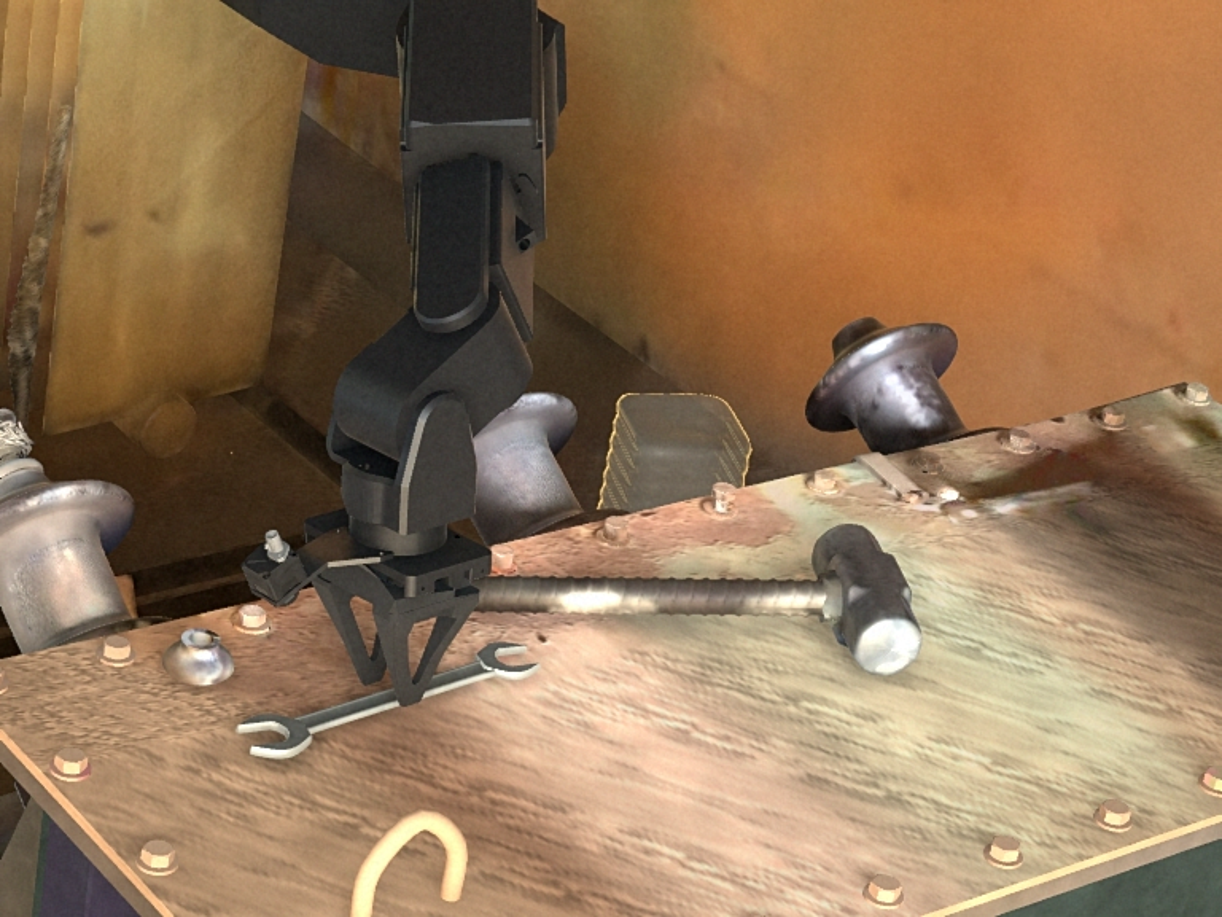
the domed metal ring breadth: 0.04 m
estimated depth of the domed metal ring: 2.10 m
depth to the sledgehammer: 2.22 m
